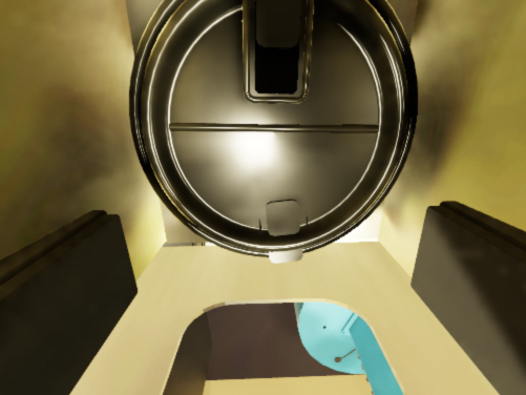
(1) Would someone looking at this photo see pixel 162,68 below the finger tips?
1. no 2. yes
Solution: 1. no
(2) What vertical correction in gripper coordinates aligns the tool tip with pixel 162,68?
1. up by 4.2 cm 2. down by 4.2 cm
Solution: 1. up by 4.2 cm
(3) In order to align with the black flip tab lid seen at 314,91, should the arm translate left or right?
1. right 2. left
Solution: 1. right
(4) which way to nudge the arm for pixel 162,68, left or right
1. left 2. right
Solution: 1. left
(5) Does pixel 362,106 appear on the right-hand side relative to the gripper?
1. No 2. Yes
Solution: 2. Yes
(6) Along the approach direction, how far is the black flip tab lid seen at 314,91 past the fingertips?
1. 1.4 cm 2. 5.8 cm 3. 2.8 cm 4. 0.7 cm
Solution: 3. 2.8 cm
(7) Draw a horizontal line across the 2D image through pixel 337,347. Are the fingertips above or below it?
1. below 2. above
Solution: 2. above
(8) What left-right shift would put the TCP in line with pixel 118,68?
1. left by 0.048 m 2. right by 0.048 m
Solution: 1. left by 0.048 m
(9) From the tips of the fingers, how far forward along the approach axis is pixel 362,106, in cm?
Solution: 2.8 cm.
